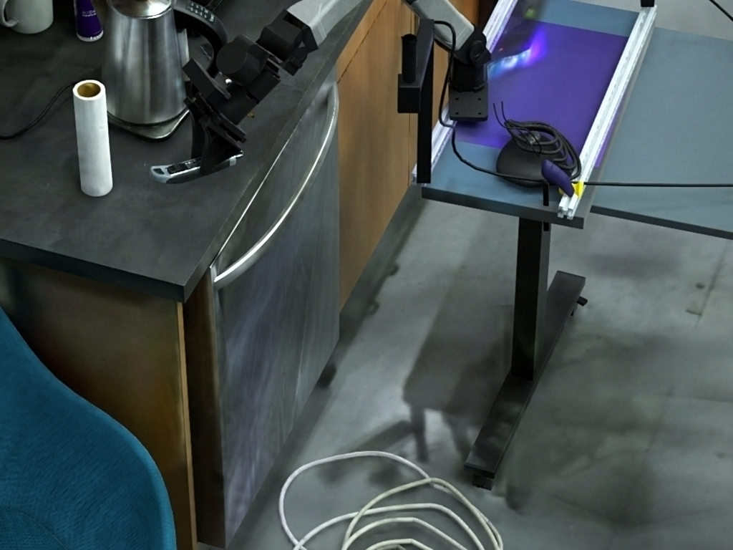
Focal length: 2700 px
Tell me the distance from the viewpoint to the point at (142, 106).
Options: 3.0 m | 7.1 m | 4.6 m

4.6 m

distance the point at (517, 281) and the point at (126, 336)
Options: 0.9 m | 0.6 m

0.9 m

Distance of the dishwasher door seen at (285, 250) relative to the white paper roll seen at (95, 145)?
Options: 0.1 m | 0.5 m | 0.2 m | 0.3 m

0.5 m

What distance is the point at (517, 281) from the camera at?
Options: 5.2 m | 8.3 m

5.2 m

